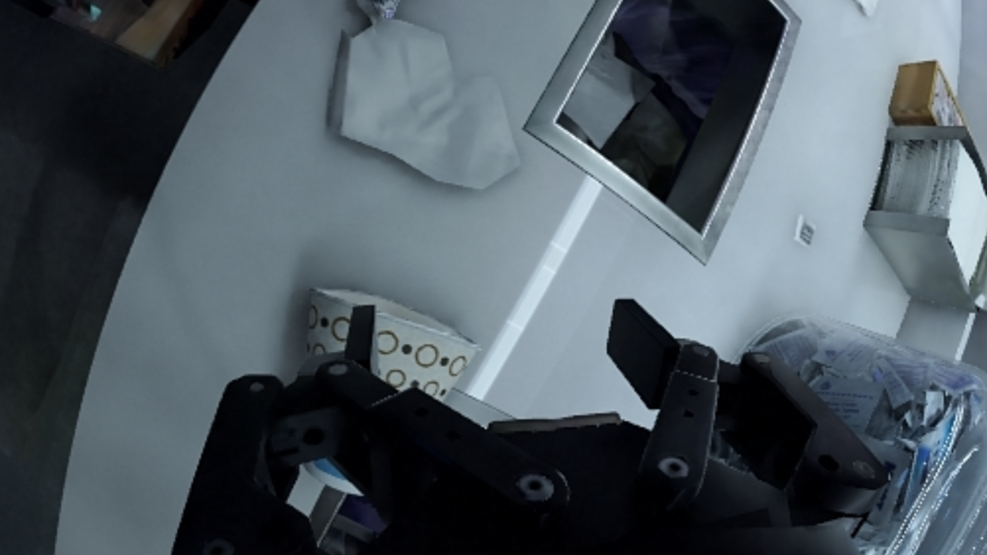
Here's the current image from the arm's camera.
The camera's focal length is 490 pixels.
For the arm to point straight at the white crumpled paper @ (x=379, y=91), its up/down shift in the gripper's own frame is 7.8 centimetres up.
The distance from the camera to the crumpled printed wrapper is 26.8 centimetres.
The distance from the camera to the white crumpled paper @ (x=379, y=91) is 28.6 centimetres.
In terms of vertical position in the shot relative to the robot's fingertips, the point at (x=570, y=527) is further down.
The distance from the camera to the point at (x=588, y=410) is 37.0 centimetres.
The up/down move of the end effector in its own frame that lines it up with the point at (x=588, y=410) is 15.0 centimetres down.
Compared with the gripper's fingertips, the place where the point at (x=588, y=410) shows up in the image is lower.
